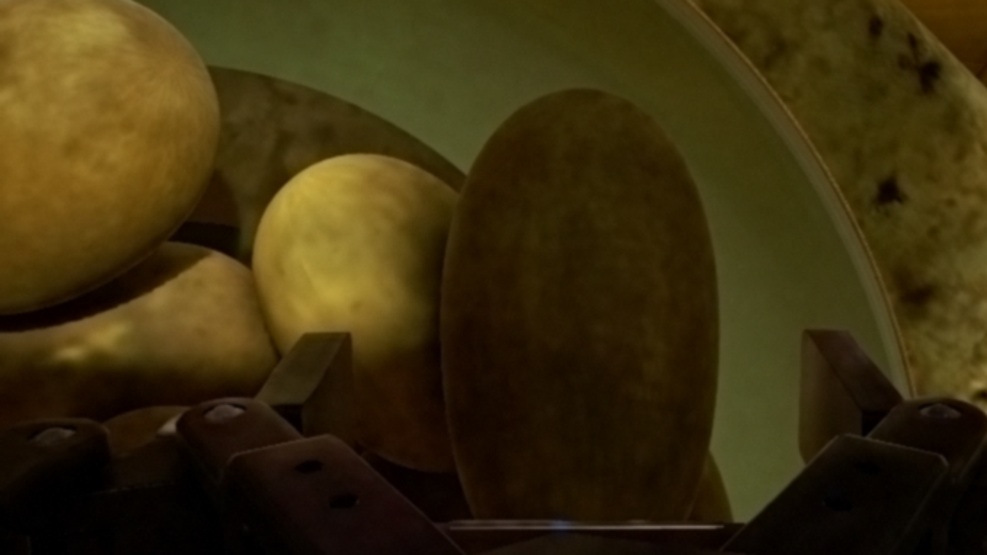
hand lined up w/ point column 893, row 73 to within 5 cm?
No.
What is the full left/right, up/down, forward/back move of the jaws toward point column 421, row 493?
3.3 cm left, then 4.2 cm down, then 4.4 cm forward.
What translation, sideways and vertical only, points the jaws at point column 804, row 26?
6.4 cm right, then 5.8 cm up.
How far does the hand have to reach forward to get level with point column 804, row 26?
~12.0 cm.
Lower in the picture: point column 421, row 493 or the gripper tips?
Point column 421, row 493.
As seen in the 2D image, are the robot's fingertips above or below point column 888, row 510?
Above.
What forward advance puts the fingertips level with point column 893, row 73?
~12.6 cm.
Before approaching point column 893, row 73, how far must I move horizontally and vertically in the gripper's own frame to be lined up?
9.1 cm right, then 4.5 cm up.
